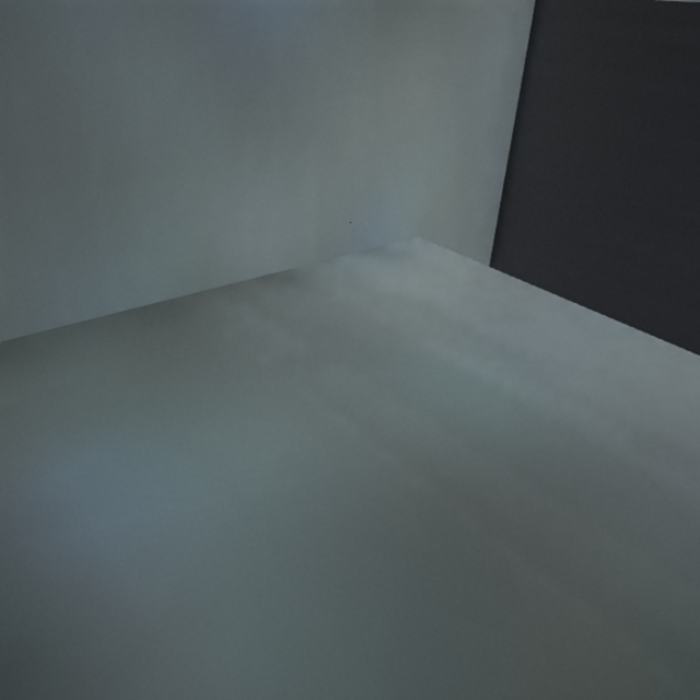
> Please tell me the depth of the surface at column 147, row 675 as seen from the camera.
25.1 cm.
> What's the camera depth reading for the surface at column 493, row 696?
25.0 cm.
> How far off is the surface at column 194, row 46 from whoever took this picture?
47.0 cm.
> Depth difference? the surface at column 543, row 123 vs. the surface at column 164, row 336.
24.2 cm.
